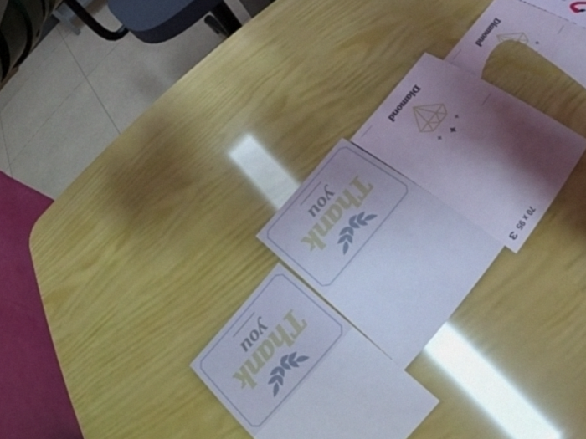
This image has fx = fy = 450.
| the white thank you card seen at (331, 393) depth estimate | 25.9 centimeters. |
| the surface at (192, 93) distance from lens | 41.6 centimeters. |
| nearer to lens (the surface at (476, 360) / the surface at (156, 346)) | The surface at (476, 360). |
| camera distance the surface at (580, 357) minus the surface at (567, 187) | -3.8 centimeters. |
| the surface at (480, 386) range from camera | 22.8 centimeters. |
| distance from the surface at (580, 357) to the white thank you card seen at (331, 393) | 14.9 centimeters. |
